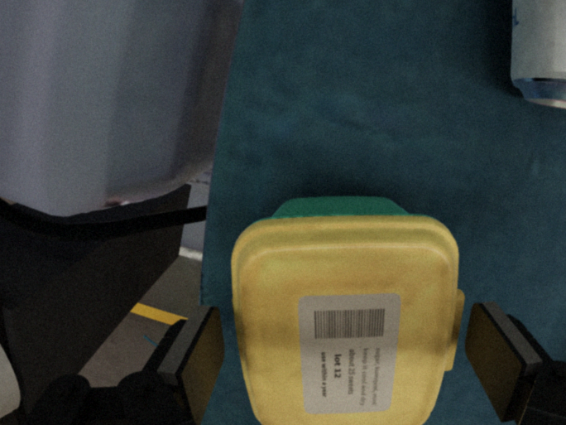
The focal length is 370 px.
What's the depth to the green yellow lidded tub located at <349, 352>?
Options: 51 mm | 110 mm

110 mm

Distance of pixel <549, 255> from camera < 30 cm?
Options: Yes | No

Yes

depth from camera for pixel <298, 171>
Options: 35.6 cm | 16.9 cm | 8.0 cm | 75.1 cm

16.9 cm

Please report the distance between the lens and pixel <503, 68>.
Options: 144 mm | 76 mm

144 mm

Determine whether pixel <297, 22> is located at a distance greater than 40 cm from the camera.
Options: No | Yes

No

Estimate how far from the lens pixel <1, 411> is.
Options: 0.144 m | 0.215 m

0.215 m

